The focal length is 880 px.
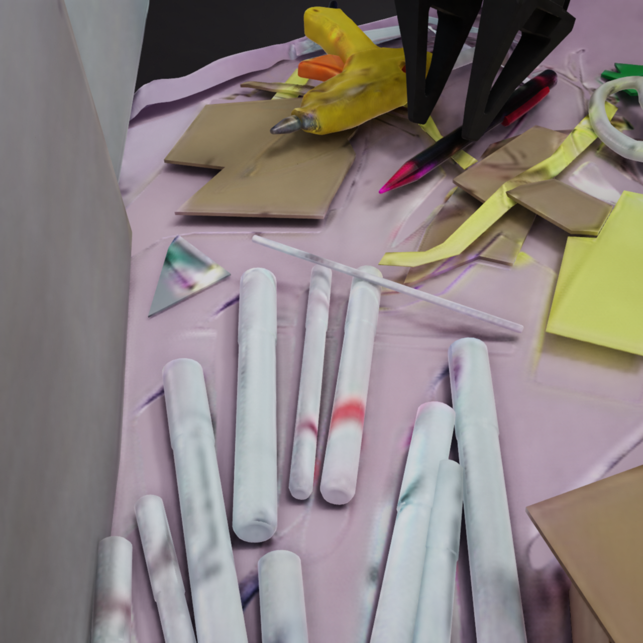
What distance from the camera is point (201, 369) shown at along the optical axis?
37.4 centimetres

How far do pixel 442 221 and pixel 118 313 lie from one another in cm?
16.9

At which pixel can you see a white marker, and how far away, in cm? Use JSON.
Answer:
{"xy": [489, 606], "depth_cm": 28.4}

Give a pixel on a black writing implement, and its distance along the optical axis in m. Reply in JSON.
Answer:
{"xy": [451, 146], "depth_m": 0.479}

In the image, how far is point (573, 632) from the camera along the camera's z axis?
288 millimetres

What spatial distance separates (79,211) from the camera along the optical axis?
34.6 cm

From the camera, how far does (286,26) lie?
7.663ft

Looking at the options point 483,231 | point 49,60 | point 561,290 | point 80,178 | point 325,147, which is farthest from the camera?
point 325,147

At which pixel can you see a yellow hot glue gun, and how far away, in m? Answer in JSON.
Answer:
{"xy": [362, 76], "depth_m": 0.506}

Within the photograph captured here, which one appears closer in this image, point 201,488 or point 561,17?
point 201,488

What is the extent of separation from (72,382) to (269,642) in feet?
0.35

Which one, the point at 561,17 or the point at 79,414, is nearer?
the point at 79,414

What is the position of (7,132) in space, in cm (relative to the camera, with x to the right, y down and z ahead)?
(-9.3, -5.6, 26.2)

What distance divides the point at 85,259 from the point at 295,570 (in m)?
0.14

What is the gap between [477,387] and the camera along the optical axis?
0.35m

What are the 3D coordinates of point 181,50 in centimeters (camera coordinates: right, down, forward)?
(-36.1, -69.6, 227.6)

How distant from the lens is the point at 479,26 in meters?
0.43

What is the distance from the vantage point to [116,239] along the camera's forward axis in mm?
418

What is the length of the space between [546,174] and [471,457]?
0.19 m

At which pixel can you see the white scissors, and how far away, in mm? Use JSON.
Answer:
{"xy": [615, 143], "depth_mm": 475}

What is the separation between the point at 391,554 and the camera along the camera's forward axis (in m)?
0.30
